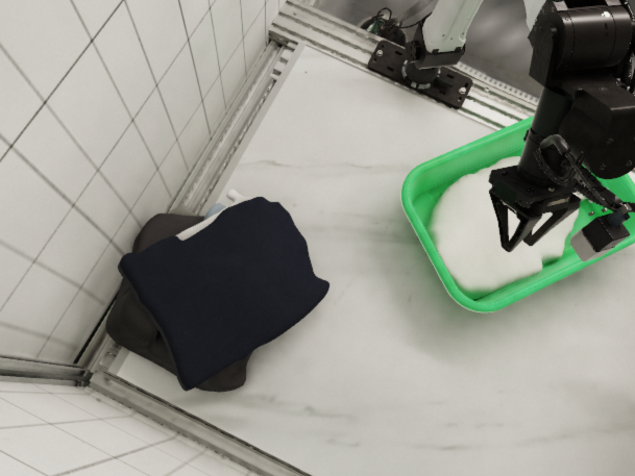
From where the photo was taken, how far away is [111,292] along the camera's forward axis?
0.953m

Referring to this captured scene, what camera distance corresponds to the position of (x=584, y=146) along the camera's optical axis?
0.503 meters

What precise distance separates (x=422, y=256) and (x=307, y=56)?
1.468ft

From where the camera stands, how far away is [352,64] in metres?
1.061

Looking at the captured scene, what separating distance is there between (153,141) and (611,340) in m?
0.823

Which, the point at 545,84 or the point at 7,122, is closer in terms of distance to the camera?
the point at 7,122

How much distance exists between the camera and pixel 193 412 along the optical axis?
2.837 ft

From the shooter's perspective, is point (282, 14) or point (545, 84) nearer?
point (545, 84)

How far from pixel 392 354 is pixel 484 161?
0.383m

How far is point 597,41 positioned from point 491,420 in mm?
612

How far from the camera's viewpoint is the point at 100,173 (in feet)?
2.332

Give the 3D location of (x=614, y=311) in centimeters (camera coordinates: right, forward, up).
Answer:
(51.7, 94.4, -12.9)

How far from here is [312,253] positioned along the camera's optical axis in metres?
0.946

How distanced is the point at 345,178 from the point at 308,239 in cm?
13.4

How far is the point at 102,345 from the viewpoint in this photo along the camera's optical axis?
36.68 inches

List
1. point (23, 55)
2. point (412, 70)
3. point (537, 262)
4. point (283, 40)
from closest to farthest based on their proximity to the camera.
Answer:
point (23, 55), point (537, 262), point (412, 70), point (283, 40)

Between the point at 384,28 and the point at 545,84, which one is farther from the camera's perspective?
the point at 384,28

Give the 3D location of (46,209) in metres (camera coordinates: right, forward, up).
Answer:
(-0.314, 0.633, 0.033)

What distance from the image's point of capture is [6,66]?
0.468 m

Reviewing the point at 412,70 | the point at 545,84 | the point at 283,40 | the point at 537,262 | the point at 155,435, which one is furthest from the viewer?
the point at 283,40

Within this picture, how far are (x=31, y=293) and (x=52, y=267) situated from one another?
1.61 inches

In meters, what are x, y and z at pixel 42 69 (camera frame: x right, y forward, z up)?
(-0.258, 0.511, 0.158)

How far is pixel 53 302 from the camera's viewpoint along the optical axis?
0.765 meters
